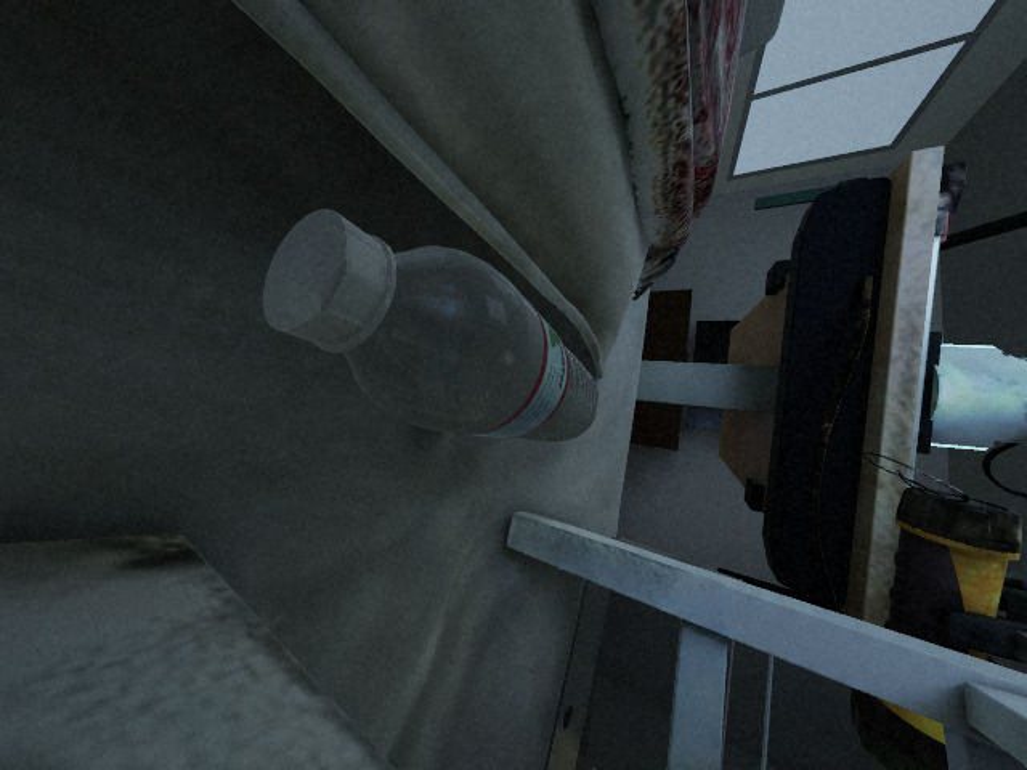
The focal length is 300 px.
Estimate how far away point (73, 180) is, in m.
0.066
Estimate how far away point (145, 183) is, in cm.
8.0
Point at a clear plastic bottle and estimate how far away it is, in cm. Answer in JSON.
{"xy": [462, 334], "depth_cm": 8.0}
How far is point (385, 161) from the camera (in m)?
0.148
